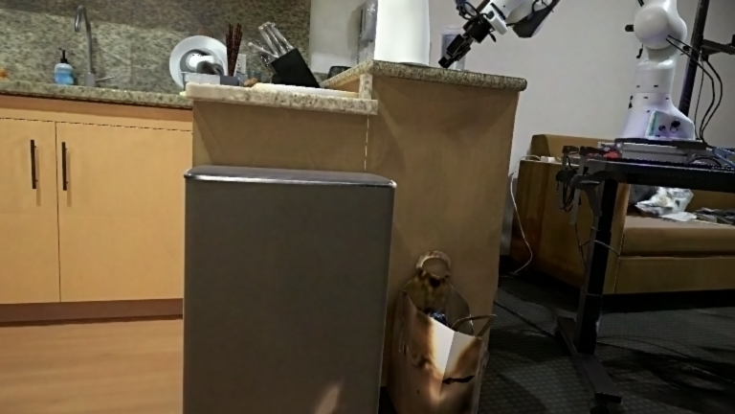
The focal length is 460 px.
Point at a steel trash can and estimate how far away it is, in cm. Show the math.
Position in the image: (320, 319)
Edge pixels: (183, 289), (387, 290)
Apparent size = √((387 - 183)² + (290 - 289)²) = 204 px
Actual size ≈ 45.2 cm
Distance = focal length × actual size / apparent size = 460 × 45.2 / 204 = 101.9 cm
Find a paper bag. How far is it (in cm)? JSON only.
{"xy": [428, 380], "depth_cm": 117.7}
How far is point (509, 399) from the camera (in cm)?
141.6
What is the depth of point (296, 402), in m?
1.08
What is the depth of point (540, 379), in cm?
155.4
